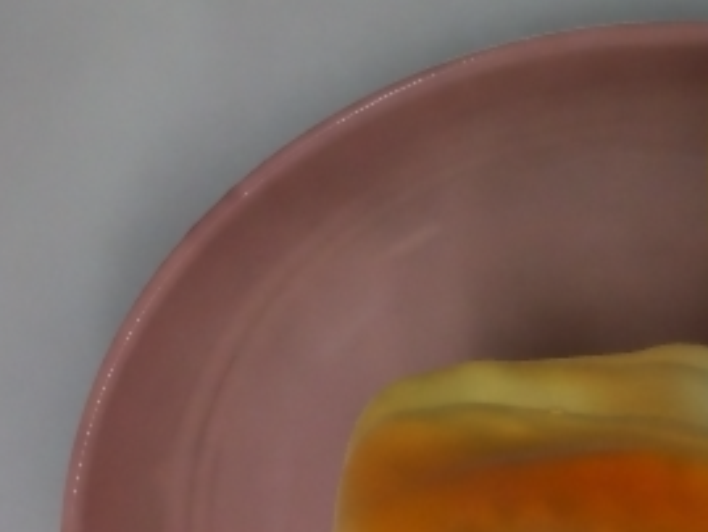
**Is it the spot at pixel (398,14) or the spot at pixel (351,467) that's farther from the camera?**
spot at pixel (398,14)

**Tell me how far into the scene the spot at pixel (30,127) sits, measured from the camera. (in m) Number only.**
0.19

**Is the separation between the spot at pixel (343,209) and the camera under 0.2 meters? (yes/no)**
Yes

**I'm wondering how far the spot at pixel (343,209) is from the spot at pixel (398,14). (in m) Number only.**
0.03

**I'd like the distance from the camera to the spot at pixel (593,51). (in m) Number only.**
0.14

**Depth to the spot at pixel (198,475), please. (in m) Number only.**
0.20

**How far away from the viewer does the spot at pixel (369,433) sit (m)? Number only.**
0.13

